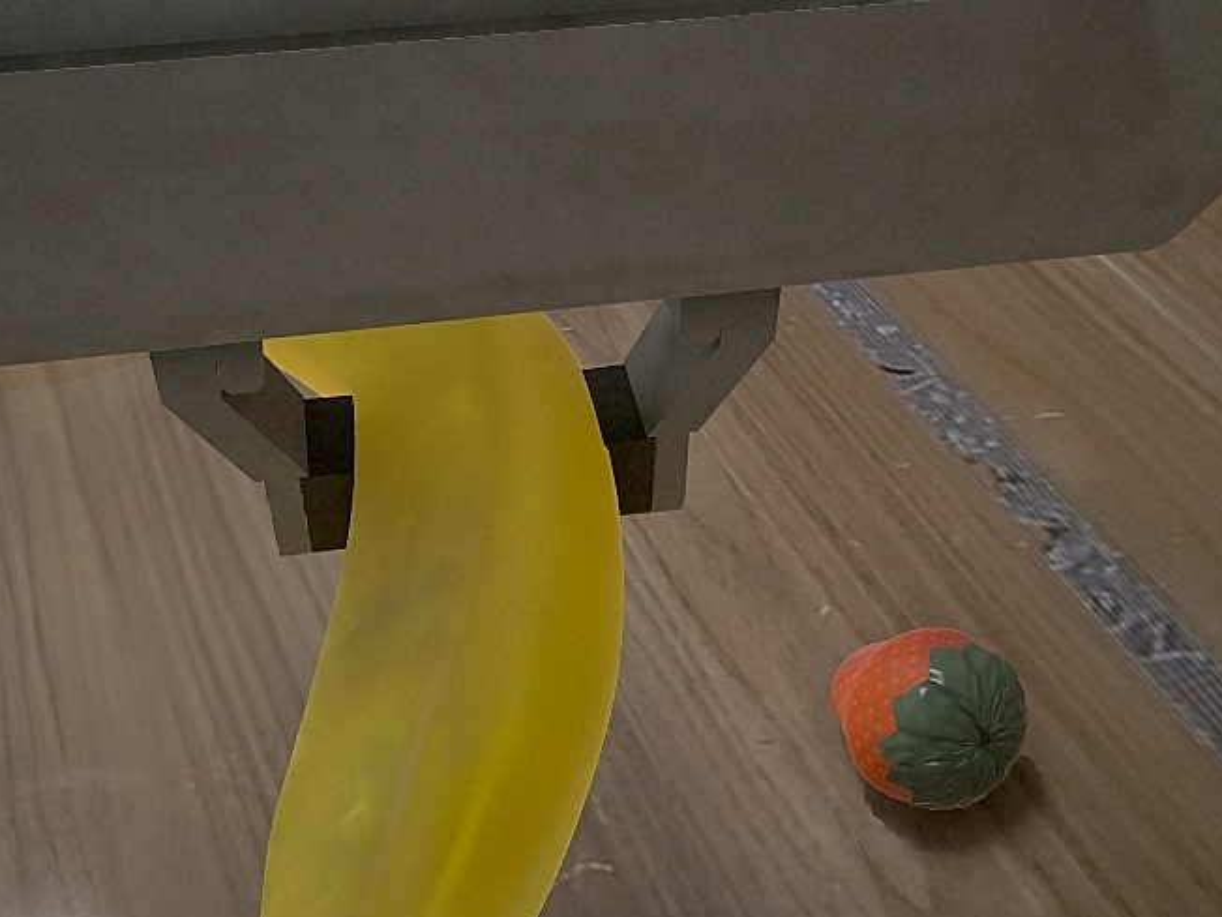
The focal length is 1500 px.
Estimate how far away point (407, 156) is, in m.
0.17
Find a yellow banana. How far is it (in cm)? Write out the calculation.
Pixel: (467, 616)
Edges: (309, 694), (614, 697)
Size in the image = √((614 - 309)² + (697 - 694)²) = 305 px
True size ≈ 3.7 cm
Depth = focal length × true size / size in the image = 1500 × 3.7 / 305 = 18.2 cm
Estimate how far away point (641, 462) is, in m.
0.22
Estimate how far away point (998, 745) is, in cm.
34.2
